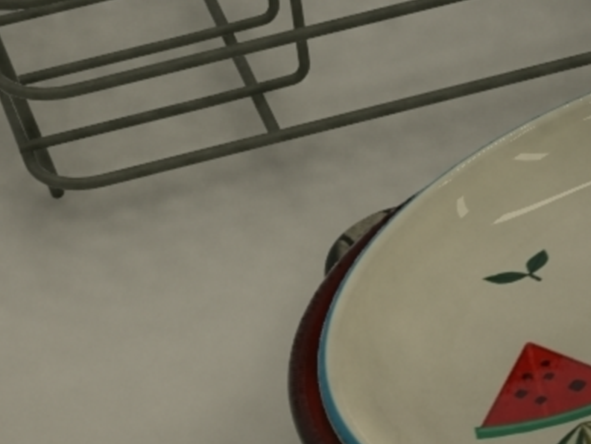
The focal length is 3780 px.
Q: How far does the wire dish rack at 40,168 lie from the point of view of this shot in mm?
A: 957 millimeters
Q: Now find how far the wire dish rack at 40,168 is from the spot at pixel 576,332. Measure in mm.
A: 183 millimeters
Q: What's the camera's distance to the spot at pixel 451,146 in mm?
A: 980 millimeters
